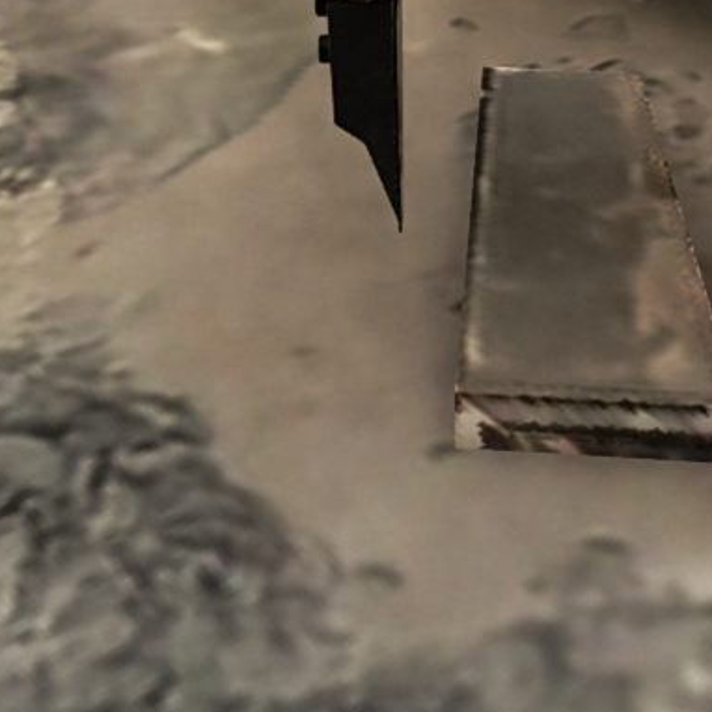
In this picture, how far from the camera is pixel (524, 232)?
Looks like 26.3 cm.

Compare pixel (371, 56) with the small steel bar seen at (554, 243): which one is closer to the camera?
Pixel (371, 56) is closer.

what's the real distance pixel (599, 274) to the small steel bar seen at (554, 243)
I'd say 1.3 cm.

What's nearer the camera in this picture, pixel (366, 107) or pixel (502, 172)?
Pixel (366, 107) is in front.

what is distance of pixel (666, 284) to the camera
Somewhere near 25.0 cm.

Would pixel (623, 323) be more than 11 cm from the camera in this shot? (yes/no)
yes

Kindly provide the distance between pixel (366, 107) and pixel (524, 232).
My estimate is 5.0 cm.

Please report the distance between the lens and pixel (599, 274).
25.3 cm from the camera.

